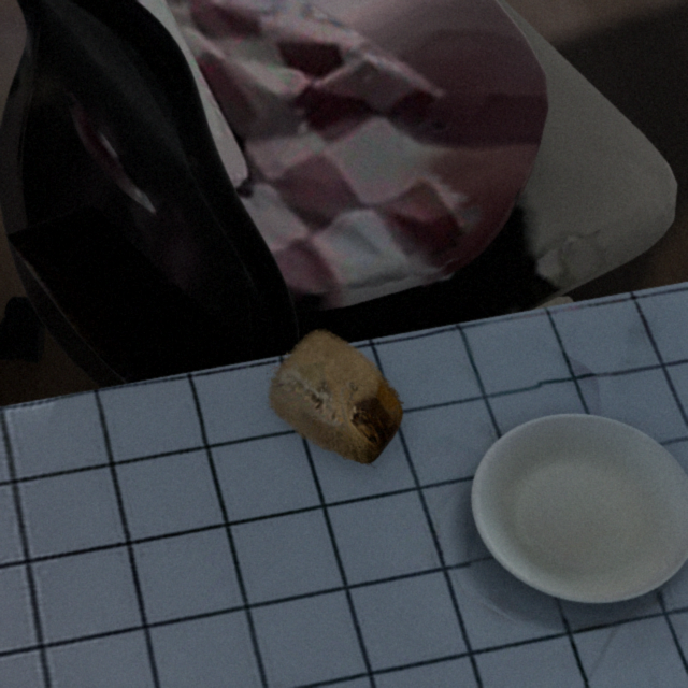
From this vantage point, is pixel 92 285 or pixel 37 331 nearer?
pixel 92 285

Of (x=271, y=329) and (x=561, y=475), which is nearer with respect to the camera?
(x=561, y=475)

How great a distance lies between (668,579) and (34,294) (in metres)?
0.929

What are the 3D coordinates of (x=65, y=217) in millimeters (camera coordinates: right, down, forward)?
(-288, -131, 2006)

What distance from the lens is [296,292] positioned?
1.854 m

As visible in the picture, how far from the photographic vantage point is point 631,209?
198.8 centimetres

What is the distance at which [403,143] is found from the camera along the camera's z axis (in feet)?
6.354

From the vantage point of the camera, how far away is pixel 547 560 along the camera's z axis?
133.2 centimetres

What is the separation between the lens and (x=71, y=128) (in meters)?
2.012

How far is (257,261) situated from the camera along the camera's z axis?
5.680 ft

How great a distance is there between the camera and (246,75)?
1.962 metres

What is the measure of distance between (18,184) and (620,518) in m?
0.948

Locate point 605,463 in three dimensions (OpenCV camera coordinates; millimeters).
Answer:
(186, 85, 1383)

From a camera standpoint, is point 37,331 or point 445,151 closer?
point 445,151

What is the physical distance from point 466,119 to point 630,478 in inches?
26.62

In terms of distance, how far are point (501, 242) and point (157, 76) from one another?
63.0 cm

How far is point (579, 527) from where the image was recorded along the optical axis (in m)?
1.350

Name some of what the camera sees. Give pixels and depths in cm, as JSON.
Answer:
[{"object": "white plate", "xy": [555, 472], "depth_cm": 137.9}]
